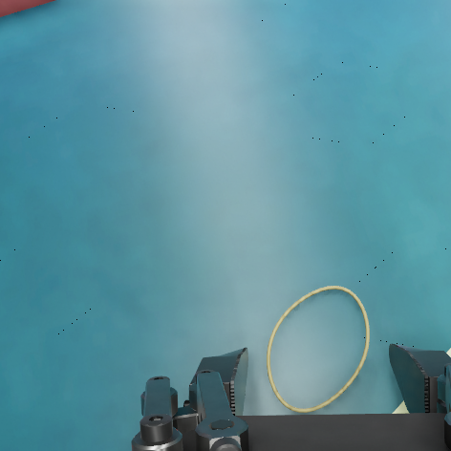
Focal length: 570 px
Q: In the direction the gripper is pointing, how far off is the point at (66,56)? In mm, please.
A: 73 mm
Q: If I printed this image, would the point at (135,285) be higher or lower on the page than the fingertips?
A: higher
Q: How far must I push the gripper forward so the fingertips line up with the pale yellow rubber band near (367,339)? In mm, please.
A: 7 mm
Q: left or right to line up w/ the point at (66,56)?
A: left
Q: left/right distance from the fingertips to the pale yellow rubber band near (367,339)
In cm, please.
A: 2.1 cm to the right
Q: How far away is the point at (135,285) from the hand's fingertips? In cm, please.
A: 8.5 cm
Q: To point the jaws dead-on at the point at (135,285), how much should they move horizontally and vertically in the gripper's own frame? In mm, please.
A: 79 mm to the left, 24 mm up
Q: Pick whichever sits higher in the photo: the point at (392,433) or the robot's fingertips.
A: the robot's fingertips
